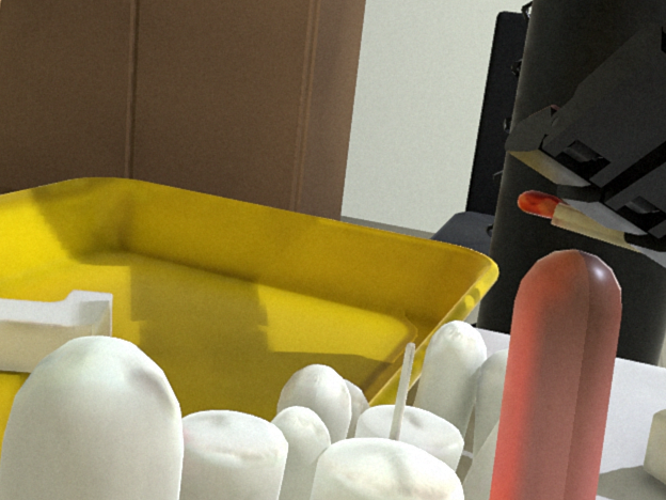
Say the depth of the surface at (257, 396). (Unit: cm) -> 40.8 centimetres
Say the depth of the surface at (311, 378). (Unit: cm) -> 17.6 centimetres
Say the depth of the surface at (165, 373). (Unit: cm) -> 42.2 centimetres
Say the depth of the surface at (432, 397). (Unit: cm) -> 19.9 centimetres
